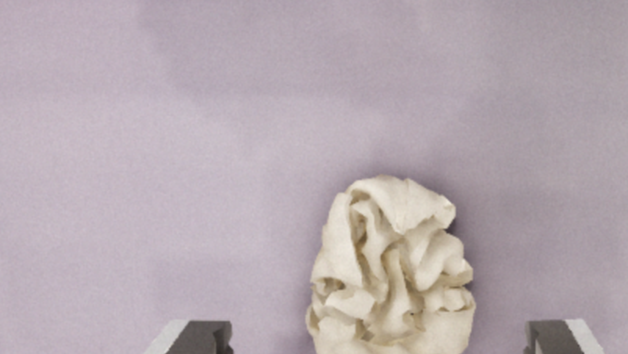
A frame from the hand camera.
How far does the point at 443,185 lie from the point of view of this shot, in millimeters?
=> 198
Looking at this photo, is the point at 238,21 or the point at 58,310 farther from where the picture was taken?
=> point at 58,310
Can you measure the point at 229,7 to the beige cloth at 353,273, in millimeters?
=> 112
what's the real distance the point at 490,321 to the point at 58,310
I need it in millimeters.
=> 193
